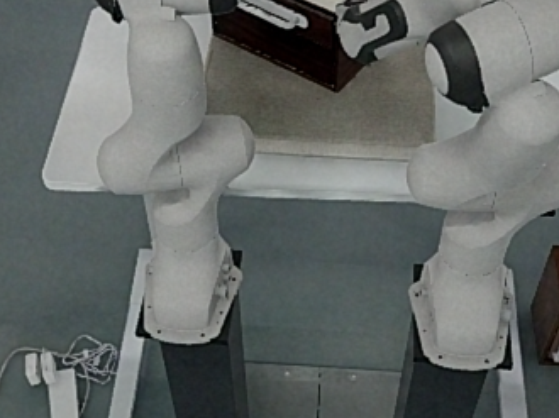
How far would I have to move to get from the point at x=12, y=215 to the point at x=363, y=357 in a straight line in feet?
4.0 ft
How much farther than the point at x=454, y=165 is the point at x=363, y=357 from the camera in feet?
4.0 ft
Does the point at x=366, y=244 or the point at x=212, y=391 sit farther from the camera?
The point at x=366, y=244
